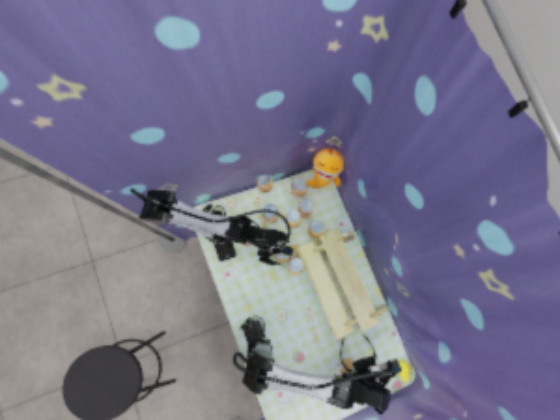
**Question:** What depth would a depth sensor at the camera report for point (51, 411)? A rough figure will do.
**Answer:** 2.0 m.

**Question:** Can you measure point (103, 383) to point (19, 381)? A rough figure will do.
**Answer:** 0.8 m.

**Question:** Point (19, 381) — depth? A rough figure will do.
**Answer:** 2.1 m.

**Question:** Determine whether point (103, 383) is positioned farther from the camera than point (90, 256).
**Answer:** Nope.

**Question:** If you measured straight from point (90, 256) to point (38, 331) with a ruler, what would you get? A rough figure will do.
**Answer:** 0.5 m.

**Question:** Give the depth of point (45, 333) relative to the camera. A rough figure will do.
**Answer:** 2.1 m.

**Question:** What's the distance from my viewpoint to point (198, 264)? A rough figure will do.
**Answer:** 2.2 m.

